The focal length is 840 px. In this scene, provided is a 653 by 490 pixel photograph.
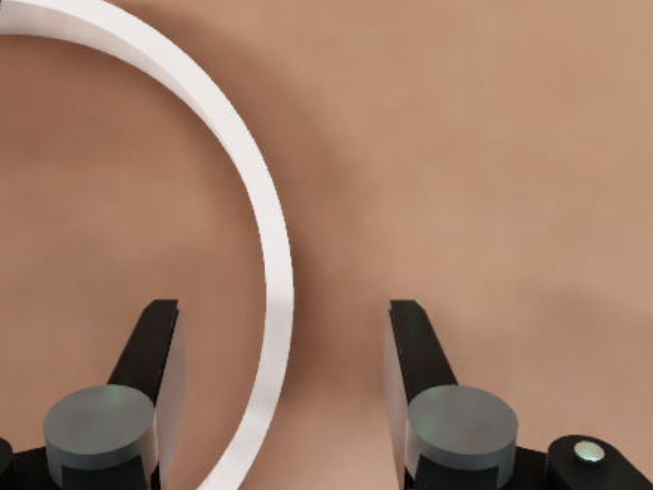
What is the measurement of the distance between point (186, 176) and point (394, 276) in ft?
0.207

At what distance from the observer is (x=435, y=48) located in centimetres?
23.3

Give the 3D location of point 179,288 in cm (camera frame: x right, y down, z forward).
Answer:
(-4.0, 1.2, 22.6)

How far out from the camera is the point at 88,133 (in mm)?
228

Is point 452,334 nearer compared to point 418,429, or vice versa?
point 418,429

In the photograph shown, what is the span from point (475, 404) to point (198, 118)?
0.124m

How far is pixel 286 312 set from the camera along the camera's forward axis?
19.8 cm

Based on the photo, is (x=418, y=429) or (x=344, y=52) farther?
(x=344, y=52)

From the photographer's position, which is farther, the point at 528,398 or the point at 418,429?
the point at 528,398

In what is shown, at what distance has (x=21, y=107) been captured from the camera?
22.8 centimetres

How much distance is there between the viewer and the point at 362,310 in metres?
0.227

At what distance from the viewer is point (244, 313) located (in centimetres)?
22.6

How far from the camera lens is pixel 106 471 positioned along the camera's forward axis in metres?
0.128

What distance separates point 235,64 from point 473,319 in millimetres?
96

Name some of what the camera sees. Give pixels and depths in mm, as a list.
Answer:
- white curved band (182, 75): 201 mm

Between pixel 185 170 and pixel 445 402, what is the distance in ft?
0.379

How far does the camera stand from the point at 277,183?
229 mm

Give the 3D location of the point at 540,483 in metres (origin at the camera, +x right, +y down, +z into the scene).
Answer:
(0.034, 0.037, 0.135)
